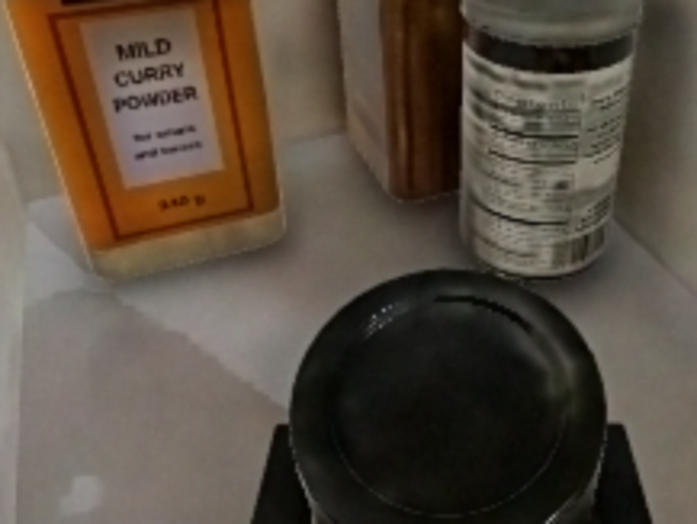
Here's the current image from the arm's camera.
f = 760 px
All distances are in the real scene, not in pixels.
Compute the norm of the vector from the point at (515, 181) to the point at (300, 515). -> Estimated: 0.166 metres.
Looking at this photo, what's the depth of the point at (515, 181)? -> Maybe 0.253 metres.
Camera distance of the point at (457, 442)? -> I'd say 0.104 metres.
